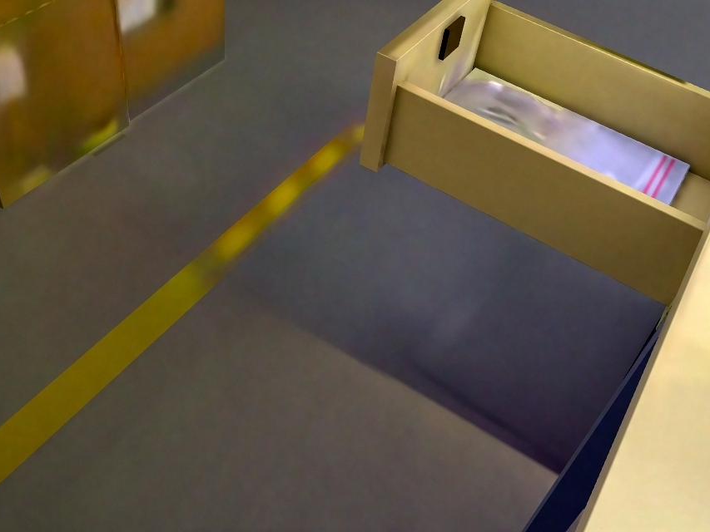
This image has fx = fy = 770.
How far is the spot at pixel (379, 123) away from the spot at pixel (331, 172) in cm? 96.0 centimeters
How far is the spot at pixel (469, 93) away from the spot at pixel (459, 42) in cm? 6.5 centimeters
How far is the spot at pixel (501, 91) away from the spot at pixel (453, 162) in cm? 15.5 centimeters
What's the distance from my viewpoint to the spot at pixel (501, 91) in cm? 80.0 centimeters
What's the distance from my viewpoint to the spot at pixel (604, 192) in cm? 62.2 centimeters
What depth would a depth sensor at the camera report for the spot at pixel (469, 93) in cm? 79.6 centimeters
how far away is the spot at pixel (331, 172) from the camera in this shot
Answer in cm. 165.5 centimeters
